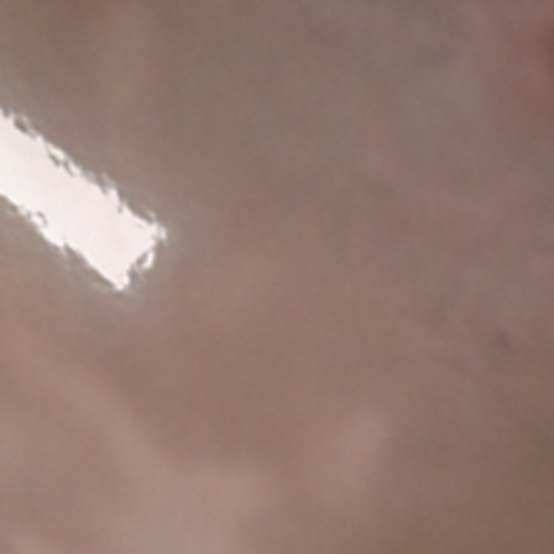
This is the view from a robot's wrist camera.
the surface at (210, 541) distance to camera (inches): 7
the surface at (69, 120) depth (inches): 7
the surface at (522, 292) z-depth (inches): 6
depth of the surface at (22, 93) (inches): 7
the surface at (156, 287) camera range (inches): 7
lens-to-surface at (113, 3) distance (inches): 6
